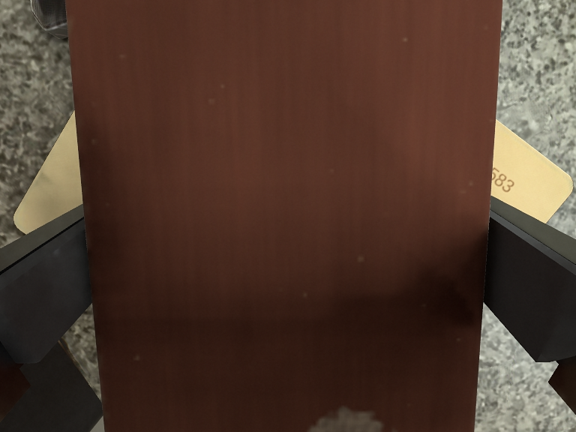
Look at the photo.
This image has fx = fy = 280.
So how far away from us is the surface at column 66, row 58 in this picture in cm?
14
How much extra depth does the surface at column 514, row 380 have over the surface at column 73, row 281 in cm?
11
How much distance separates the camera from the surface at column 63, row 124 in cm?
15
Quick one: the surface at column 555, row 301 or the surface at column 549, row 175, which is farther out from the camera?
surface at column 549, row 175
